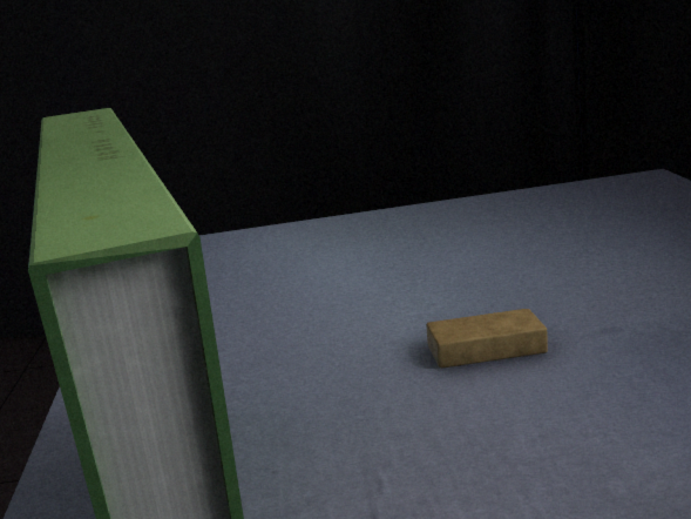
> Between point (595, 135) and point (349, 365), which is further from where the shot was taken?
point (595, 135)
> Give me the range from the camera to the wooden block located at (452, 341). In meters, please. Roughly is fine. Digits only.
0.42
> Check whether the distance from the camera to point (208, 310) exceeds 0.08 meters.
yes
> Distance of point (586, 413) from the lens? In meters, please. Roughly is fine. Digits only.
0.37
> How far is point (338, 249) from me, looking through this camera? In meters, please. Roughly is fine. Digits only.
0.63
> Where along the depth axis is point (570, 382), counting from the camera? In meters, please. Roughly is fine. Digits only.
0.39
